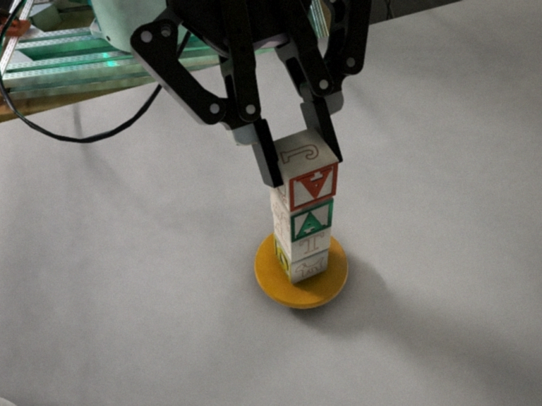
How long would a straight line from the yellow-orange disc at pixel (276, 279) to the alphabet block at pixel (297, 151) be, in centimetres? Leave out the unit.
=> 13.1
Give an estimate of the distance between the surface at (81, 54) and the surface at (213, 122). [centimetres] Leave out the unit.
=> 57.1
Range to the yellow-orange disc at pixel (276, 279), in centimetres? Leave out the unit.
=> 35.3
